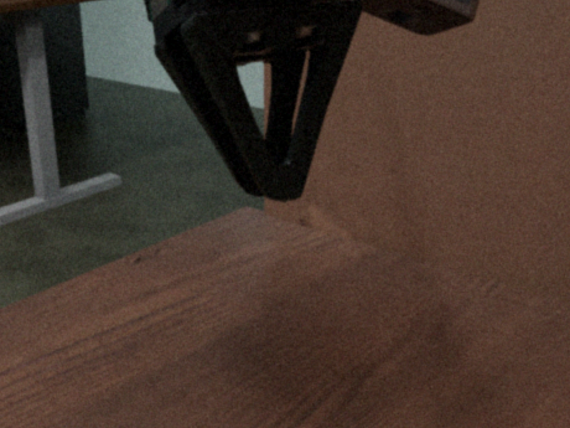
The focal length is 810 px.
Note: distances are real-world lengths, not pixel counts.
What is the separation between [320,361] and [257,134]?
0.878 feet

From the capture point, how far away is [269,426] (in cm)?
48.3

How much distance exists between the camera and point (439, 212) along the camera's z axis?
27.02 inches

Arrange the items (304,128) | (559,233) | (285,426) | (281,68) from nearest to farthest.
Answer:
(304,128) < (281,68) < (285,426) < (559,233)

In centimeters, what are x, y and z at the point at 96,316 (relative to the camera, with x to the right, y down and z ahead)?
(-14.4, 7.8, 60.8)

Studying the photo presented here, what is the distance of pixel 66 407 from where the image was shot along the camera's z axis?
0.497m

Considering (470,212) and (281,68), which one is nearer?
(281,68)

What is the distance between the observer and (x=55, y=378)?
527mm

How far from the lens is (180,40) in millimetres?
349

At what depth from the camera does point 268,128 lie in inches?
14.47

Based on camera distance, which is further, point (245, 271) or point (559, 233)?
point (245, 271)

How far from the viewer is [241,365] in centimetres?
54.7

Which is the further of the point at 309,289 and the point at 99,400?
the point at 309,289

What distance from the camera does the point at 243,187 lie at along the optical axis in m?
0.358

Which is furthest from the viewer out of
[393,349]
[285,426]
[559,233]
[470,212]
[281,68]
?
[470,212]

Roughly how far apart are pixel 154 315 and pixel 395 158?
0.803ft

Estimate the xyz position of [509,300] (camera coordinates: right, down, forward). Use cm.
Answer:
(17.3, 6.7, 64.1)

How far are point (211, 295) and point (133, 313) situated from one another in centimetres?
6.5

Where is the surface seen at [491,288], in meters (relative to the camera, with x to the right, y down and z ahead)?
(0.164, 0.060, 0.661)

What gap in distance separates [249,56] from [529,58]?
314 millimetres

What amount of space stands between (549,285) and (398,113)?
182 millimetres

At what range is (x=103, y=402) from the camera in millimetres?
502

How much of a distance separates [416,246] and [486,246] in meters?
0.064
